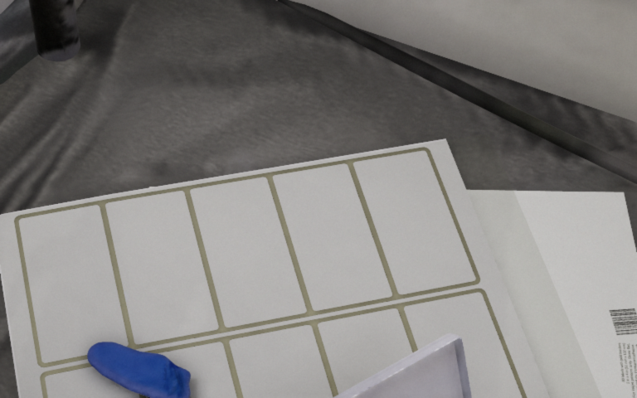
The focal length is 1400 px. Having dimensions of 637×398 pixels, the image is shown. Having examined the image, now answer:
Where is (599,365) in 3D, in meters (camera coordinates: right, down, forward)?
(0.157, 0.093, 0.783)

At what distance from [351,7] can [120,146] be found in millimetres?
181

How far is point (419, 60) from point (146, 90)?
17.6cm

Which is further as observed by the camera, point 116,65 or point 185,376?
point 116,65

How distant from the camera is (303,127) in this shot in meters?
0.87

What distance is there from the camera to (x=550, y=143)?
0.88 metres

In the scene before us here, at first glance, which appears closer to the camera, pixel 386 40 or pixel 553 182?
pixel 553 182

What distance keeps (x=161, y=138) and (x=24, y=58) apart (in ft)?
0.35

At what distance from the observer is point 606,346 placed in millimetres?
791

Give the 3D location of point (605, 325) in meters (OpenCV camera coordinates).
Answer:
(0.164, 0.072, 0.799)

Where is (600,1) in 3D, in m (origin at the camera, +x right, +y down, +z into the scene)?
(0.168, -0.118, 0.834)

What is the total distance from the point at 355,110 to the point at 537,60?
12.0 cm

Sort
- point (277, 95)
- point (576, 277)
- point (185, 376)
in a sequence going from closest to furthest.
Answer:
point (185, 376) → point (576, 277) → point (277, 95)

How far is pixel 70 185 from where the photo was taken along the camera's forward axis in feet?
2.74

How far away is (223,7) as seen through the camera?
3.056 feet

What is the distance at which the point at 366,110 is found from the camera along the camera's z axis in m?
0.89

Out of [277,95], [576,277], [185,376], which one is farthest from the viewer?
[277,95]

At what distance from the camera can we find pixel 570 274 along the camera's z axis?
32.22 inches

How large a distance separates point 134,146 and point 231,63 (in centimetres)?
9.1

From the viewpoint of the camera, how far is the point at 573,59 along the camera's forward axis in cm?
87.7

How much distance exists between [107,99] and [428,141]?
20.2 cm

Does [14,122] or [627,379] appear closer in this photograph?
[627,379]

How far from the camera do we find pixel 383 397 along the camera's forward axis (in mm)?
652
